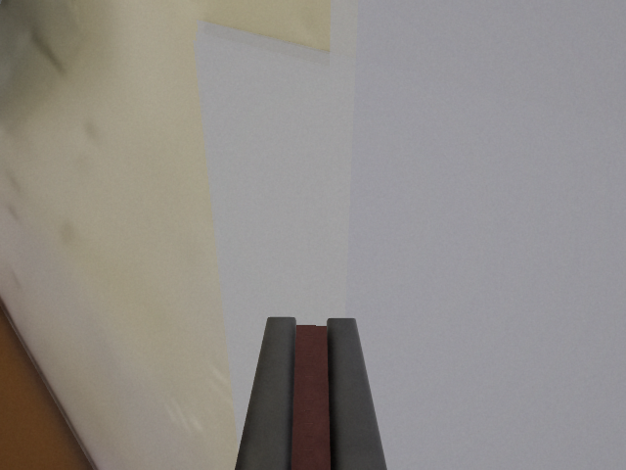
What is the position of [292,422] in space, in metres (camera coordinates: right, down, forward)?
(-0.002, 0.023, 0.083)

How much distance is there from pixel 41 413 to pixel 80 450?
2.3 cm

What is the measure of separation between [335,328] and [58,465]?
231 millimetres

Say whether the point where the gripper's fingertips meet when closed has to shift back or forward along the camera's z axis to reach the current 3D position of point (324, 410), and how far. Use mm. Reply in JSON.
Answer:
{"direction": "back", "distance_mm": 18}

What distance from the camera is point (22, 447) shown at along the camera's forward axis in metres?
0.28

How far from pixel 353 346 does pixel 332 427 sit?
0.01 m

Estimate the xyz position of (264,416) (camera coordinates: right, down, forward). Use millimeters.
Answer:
(-6, 22, 82)

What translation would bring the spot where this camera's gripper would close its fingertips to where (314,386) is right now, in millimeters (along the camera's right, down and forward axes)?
(0, -3, -15)

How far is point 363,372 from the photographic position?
8.8 centimetres

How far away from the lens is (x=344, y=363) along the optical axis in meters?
0.09

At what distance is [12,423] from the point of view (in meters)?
0.28

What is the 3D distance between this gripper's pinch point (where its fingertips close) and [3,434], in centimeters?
22.6

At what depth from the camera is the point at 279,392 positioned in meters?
0.09

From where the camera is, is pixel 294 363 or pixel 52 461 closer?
pixel 294 363

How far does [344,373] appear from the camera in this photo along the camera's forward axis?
0.288ft

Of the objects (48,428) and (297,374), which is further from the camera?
(48,428)

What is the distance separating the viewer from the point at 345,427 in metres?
0.08

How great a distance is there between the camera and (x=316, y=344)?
3.70 inches

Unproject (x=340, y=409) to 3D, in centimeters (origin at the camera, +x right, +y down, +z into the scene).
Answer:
(0.3, 2.1, 8.2)

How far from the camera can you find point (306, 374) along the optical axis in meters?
0.09

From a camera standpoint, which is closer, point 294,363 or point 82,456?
point 294,363
